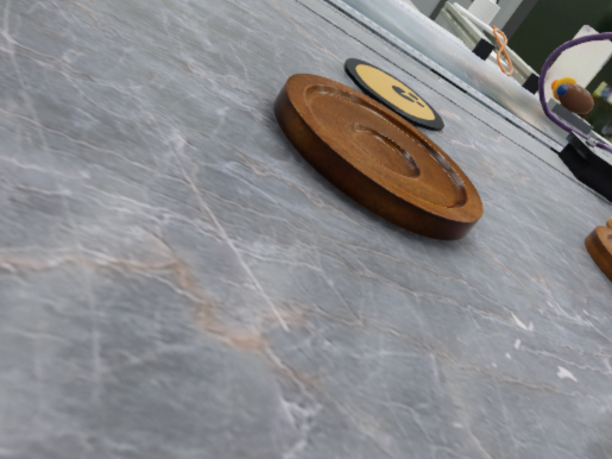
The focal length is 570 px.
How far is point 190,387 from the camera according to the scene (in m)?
0.11

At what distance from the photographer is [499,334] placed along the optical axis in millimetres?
200

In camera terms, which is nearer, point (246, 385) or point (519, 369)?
point (246, 385)

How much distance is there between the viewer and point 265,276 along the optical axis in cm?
15.4

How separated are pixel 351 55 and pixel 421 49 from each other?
0.25 metres

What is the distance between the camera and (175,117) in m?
0.20

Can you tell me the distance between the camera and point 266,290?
0.492ft

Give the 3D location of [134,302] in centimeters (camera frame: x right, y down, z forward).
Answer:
(-3.6, 1.5, 12.3)

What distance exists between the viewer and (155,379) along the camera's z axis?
11.1 cm

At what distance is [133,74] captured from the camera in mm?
208

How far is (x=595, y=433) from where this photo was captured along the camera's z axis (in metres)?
0.18

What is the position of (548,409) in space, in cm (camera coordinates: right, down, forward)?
(7.8, 5.8, 17.7)

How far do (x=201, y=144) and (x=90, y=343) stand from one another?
0.319 ft

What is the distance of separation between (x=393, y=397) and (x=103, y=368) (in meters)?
0.07

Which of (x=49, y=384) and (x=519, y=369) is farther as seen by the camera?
(x=519, y=369)

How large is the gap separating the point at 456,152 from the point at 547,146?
0.29 meters

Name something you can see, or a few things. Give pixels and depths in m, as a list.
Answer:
- brown wooden coaster (322, 121): 0.246 m

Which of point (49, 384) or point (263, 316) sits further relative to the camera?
point (263, 316)
